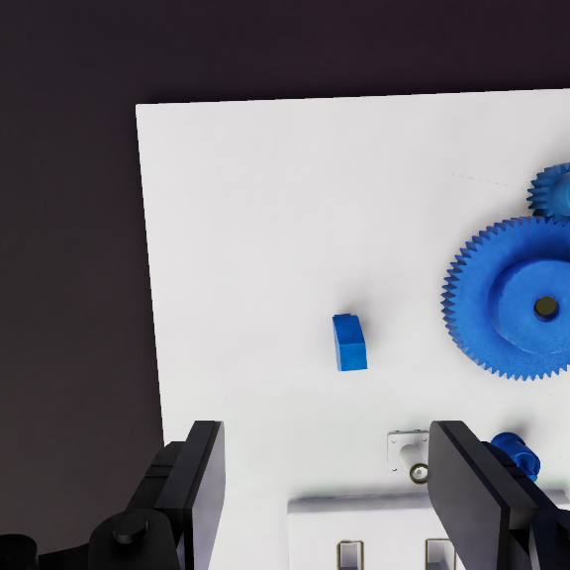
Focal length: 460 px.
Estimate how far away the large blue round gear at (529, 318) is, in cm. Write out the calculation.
Actual size ≈ 6.1 cm
Edge pixels: (529, 215), (529, 379)
Apparent size = 379 − 215 = 164 px
Distance = focal length × actual size ÷ apparent size = 460 × 6.1 ÷ 164 = 17.1 cm
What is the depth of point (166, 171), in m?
0.171
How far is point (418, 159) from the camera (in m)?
0.171
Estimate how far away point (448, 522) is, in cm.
10.3
